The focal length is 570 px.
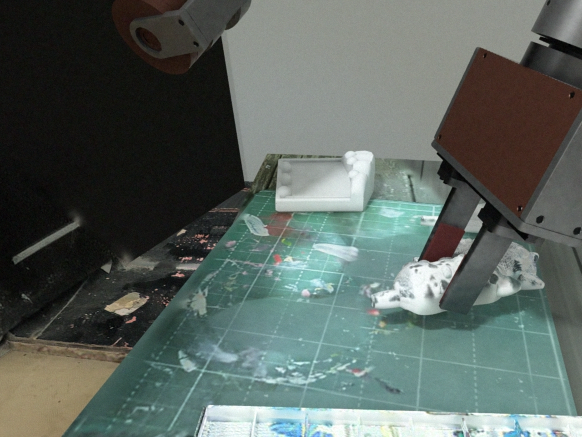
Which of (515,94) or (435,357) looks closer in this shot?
(515,94)

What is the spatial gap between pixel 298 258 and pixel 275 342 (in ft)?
0.414

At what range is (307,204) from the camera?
0.628 m

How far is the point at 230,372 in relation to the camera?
0.406 metres

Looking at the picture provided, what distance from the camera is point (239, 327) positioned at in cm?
45.3

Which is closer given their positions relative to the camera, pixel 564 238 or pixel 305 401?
pixel 564 238

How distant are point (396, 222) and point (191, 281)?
0.752 feet

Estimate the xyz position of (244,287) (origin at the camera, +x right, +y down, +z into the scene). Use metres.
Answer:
(-0.041, 0.061, 0.503)

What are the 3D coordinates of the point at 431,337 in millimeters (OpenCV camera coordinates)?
(107, 91, 437)

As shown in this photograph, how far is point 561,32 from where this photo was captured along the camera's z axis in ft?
1.125

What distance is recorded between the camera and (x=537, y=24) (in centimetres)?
36.0

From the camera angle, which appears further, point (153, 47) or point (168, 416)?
point (153, 47)

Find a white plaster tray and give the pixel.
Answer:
(358,172)

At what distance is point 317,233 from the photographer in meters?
0.592

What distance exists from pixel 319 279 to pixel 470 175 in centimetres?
17.4

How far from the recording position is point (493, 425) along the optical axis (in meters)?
0.346

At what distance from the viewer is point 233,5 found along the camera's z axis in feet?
1.436

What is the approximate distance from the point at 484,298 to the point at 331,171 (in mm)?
328
